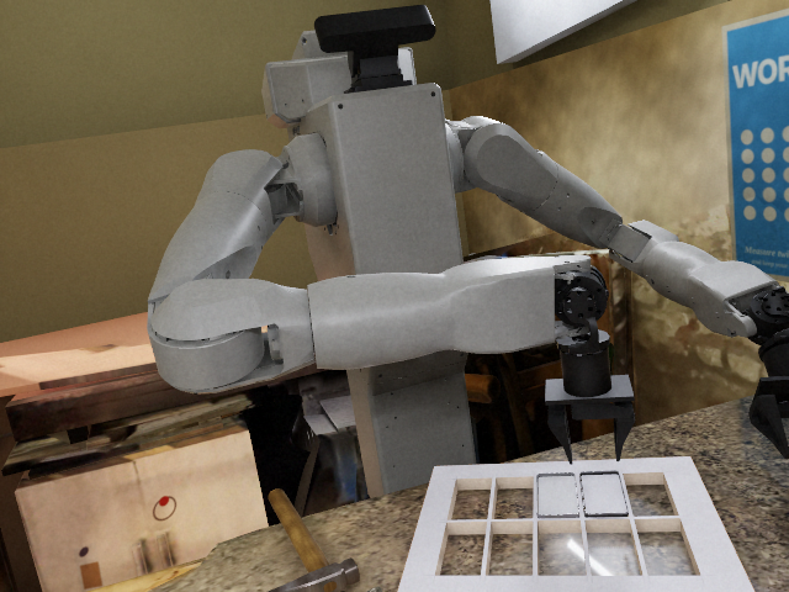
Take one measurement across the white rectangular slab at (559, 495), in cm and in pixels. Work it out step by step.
Actual size ≈ 4.8 cm
Edge pixels: (539, 495), (576, 495)
Apparent size = 576 - 539 = 37 px
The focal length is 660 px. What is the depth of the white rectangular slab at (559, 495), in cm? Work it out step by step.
Depth = focal length × actual size / apparent size = 660 × 4.8 / 37 = 85.6 cm
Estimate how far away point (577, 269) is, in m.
0.763
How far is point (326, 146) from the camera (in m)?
1.072
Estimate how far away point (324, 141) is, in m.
1.073
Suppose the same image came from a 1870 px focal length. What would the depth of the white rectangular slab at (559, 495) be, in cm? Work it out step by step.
Depth = focal length × actual size / apparent size = 1870 × 4.8 / 37 = 242.6 cm
